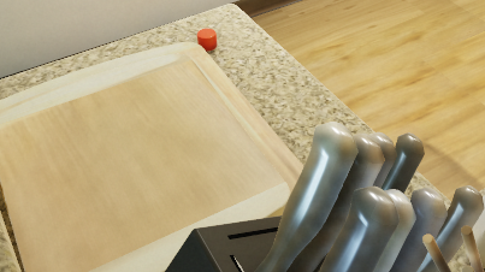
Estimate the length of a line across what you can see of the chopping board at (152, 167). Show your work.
Real size ≈ 29.6 cm
Endpoints: (10, 221), (247, 132)
Size in pixels = √((247 − 10)² + (221 − 132)²) = 253 px
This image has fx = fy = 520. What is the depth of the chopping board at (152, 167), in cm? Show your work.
Depth = focal length × real size / size in pixels = 520 × 29.6 / 253 = 60.8 cm
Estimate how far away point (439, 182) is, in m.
1.775
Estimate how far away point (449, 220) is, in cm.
32.0
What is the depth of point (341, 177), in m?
0.272
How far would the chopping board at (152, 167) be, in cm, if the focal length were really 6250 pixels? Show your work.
Depth = focal length × real size / size in pixels = 6250 × 29.6 / 253 = 731.2 cm
